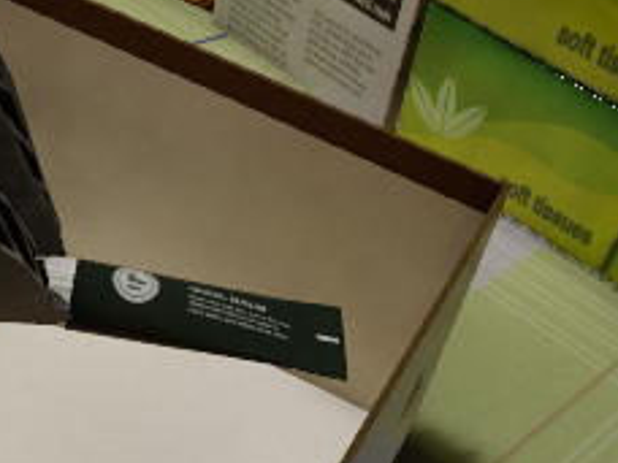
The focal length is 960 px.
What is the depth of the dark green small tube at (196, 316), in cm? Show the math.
Real size ≈ 6.3 cm
Endpoints: (71, 293), (343, 343)
Size in pixels = sqrt((343 - 71)^2 + (343 - 293)^2) = 277 px
Distance = focal length * real size / size in pixels = 960 * 6.3 / 277 = 21.8 cm
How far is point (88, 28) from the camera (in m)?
0.317
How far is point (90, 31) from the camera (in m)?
0.317
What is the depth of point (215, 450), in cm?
34.1
